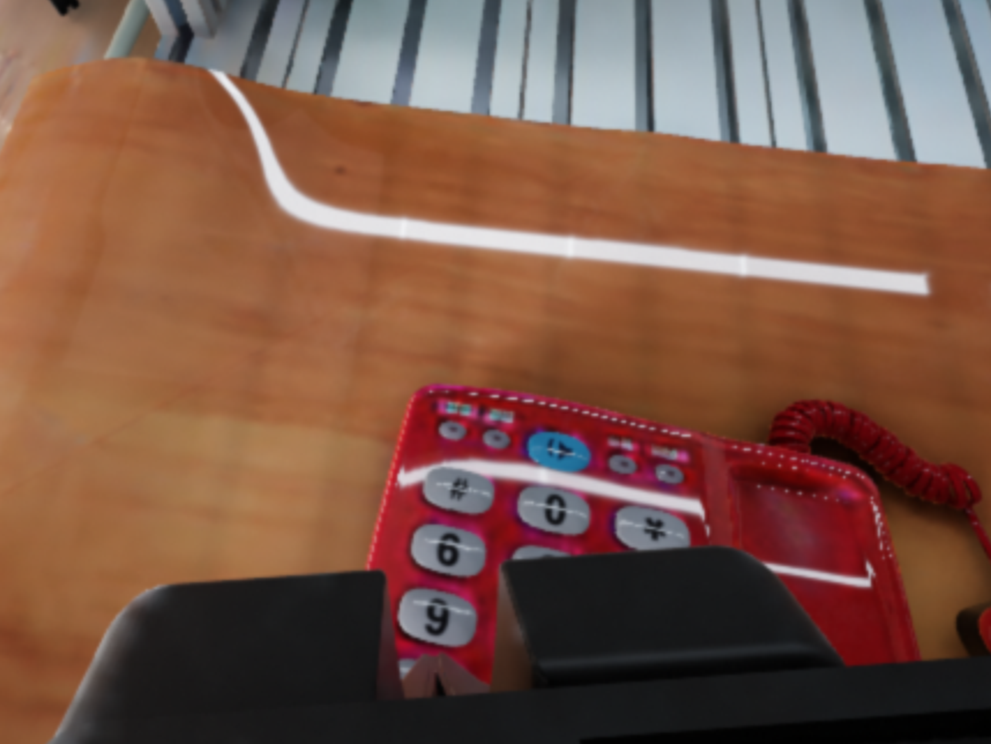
**Moving forward 0.04 metres along where it's aimed, does the hand stay short of the red coiled telephone cord near (x=798, y=426)?**
Yes

**How much do the fingers need to go left or right to get in line with the red coiled telephone cord near (x=798, y=426)? Round it.**
Right by 0.14 metres

**how far do the fingers have to go forward to get to the point at (x=271, y=523)
Round it.**
0.09 metres

**How far forward is the point at (x=544, y=481), measured from the fingertips along where the gripper points? Round it.**
0.06 metres

